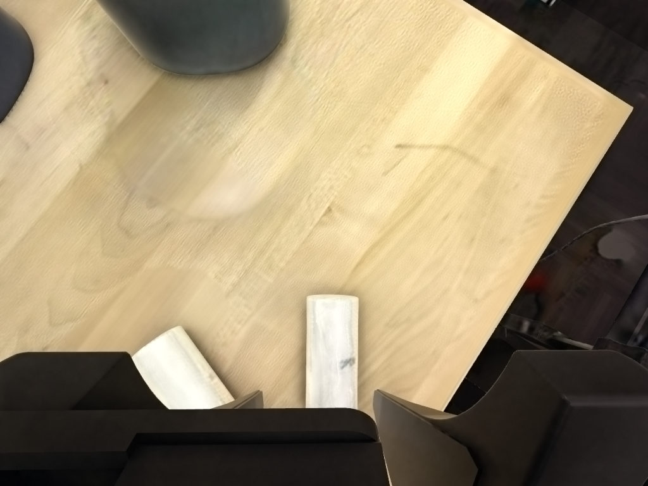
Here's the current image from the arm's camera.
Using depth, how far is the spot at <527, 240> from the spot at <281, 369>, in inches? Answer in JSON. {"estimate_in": 8.0}
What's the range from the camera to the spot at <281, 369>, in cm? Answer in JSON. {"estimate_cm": 19.7}
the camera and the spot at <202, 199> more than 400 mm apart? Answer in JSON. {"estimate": false}
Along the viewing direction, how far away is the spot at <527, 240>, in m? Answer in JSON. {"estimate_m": 0.210}
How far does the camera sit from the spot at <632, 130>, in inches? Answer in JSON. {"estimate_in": 45.1}
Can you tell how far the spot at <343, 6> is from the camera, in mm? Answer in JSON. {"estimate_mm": 231}
